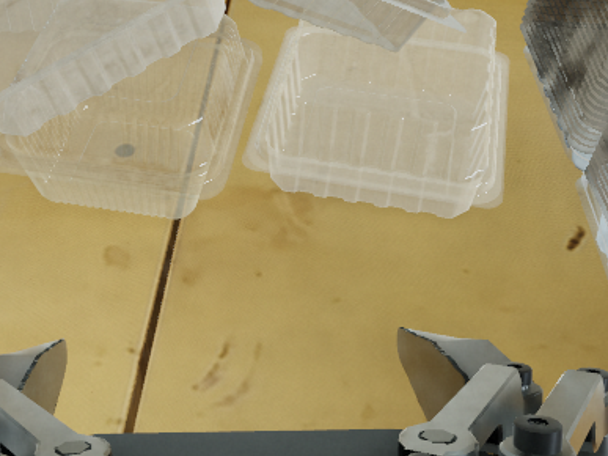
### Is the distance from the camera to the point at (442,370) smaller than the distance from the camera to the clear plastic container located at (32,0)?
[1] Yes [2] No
1

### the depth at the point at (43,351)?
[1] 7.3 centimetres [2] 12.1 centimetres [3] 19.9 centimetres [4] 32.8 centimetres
3

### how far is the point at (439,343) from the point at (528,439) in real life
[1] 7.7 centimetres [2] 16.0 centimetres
1

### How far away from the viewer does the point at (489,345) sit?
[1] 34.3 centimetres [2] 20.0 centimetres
2

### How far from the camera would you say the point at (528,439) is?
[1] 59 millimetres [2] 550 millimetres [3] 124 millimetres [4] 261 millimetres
3

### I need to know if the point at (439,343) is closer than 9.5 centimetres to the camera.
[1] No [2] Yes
1

